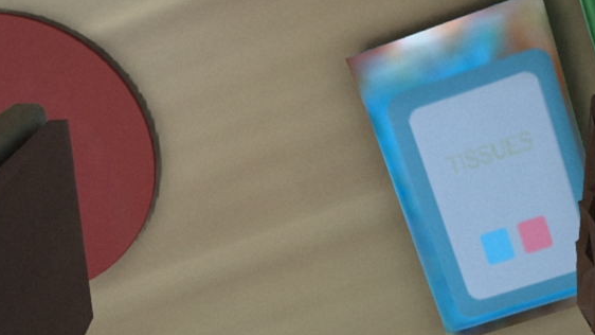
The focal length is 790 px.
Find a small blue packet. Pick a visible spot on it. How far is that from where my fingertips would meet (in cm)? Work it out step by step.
Where the fingertips would meet: at (329, 210), depth ≈ 8.8 cm
Small blue packet: at (438, 124), depth ≈ 21.3 cm
Ahead = object depth − fingertip depth = 21.3 − 8.8 = 12.5 cm
Right of the fingertips ≈ 3.3 cm
Down from the fingertips ≈ -0.5 cm
Total distance = √(ahead² + right² + down²) = √(12.5² + 3.3² + (-0.5)²) = 12.9 cm
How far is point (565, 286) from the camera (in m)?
0.227
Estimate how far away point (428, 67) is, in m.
0.214
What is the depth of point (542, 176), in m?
0.217
